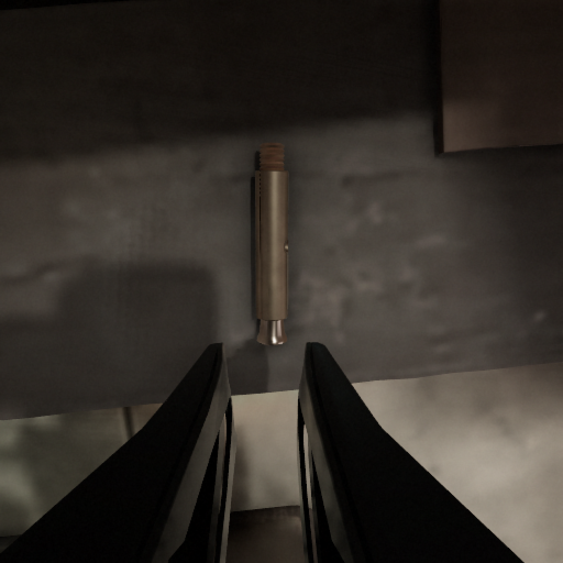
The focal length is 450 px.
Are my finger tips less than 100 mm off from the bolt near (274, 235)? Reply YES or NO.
YES
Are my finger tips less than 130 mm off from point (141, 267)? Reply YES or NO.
YES
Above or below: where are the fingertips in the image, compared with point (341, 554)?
above
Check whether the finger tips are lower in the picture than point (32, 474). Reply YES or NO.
NO
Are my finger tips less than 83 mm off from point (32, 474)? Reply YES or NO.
NO
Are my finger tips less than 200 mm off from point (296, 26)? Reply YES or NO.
YES
